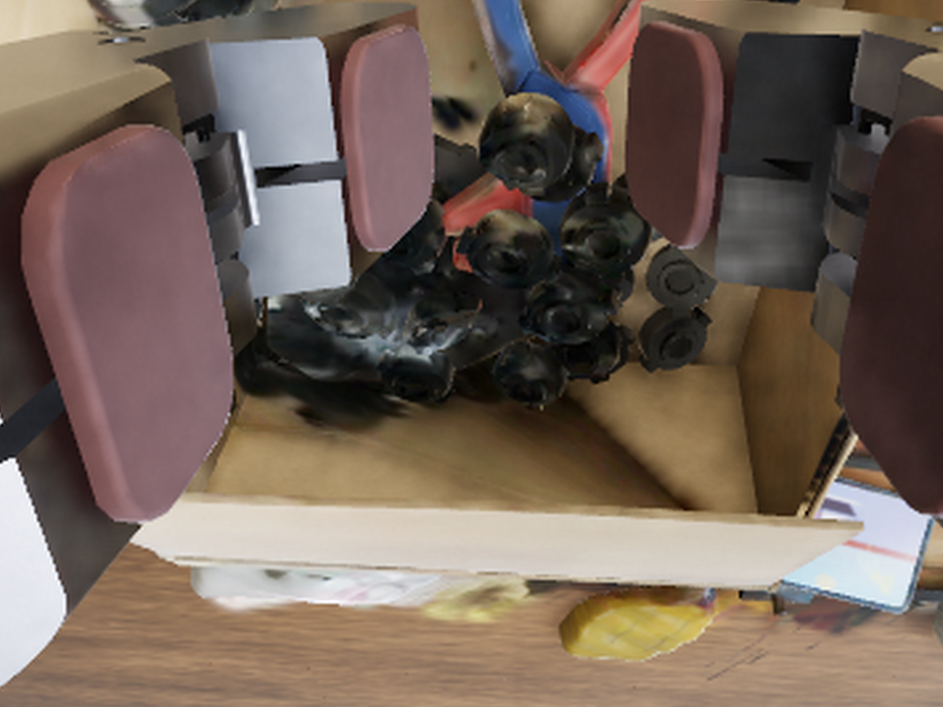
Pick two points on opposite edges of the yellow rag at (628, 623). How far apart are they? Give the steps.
Real size ≈ 13.2 cm
Edge pixels: (558, 623), (709, 623)
Size in pixels = 709 - 558 = 151 px
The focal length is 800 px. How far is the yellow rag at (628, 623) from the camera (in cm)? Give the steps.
Distance from the camera = focal length · real size / size in pixels = 800 · 13.2 / 151 = 69.9 cm
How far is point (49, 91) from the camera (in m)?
0.06
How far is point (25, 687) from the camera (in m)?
0.93
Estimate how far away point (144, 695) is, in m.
0.93
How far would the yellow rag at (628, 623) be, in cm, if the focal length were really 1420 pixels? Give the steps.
Distance from the camera = focal length · real size / size in pixels = 1420 · 13.2 / 151 = 124.1 cm
